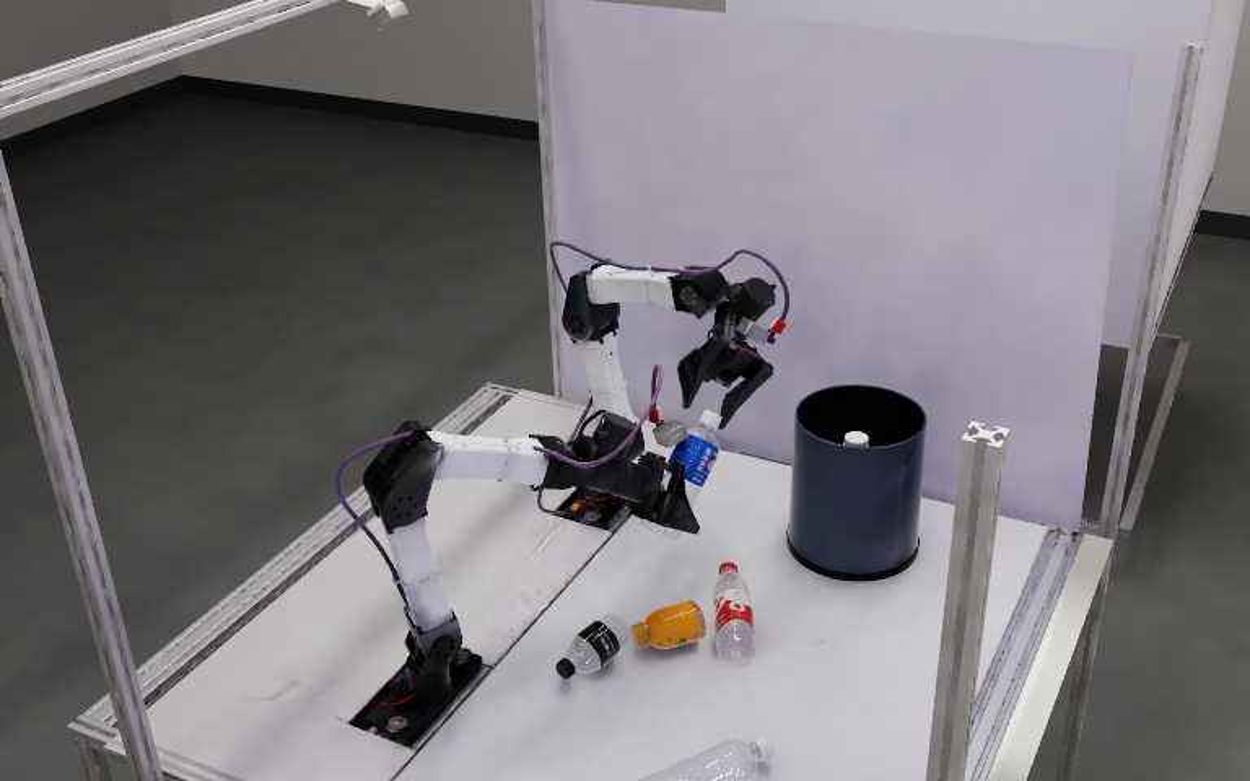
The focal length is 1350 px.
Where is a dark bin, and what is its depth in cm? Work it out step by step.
Position in the image: (876, 495)
Opposite edges: (850, 580), (862, 384)
Apparent size = sqrt((862 - 850)^2 + (580 - 384)^2) = 196 px
Actual size: about 34.7 cm
Depth = focal length * actual size / apparent size = 1350 * 34.7 / 196 = 239.0 cm
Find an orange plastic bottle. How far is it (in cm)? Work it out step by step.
Position in the image: (664, 632)
Opposite edges: (643, 634), (704, 616)
Apparent size = sqrt((704 - 643)^2 + (634 - 616)^2) = 64 px
Actual size: about 10.2 cm
Depth = focal length * actual size / apparent size = 1350 * 10.2 / 64 = 215.2 cm
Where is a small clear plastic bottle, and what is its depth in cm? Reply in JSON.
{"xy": [611, 630], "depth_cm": 211.1}
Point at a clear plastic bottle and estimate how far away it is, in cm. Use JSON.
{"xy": [738, 619], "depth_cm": 212.7}
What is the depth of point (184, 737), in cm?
201.3
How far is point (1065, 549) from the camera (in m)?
2.40
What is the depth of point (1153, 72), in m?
2.89
